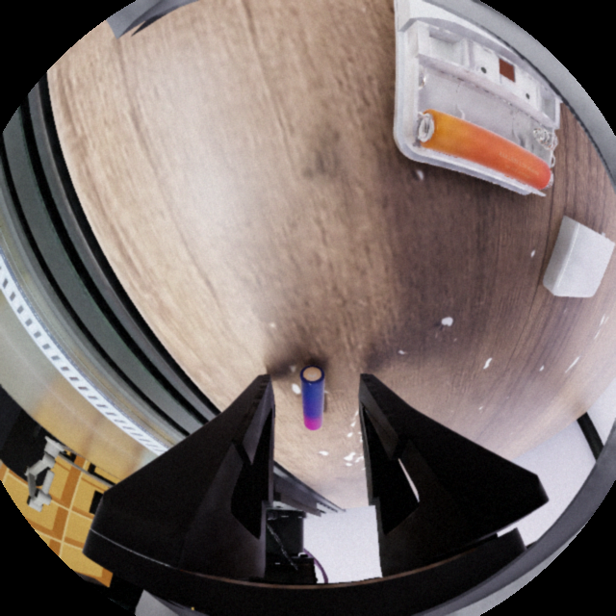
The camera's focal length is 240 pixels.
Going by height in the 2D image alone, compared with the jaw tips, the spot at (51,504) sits lower.
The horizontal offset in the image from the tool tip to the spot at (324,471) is 0.5 inches right.
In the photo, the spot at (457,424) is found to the right of the gripper.
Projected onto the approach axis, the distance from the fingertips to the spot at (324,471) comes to 1.5 inches.
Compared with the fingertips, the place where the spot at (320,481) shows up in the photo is lower.
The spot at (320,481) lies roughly 8.0 inches from the fingertips.
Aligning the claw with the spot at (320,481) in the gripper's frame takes 0.4 inches right and 7.8 inches down.
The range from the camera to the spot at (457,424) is 5.9 inches.
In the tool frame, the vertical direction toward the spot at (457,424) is down.
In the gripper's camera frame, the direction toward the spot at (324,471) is down.
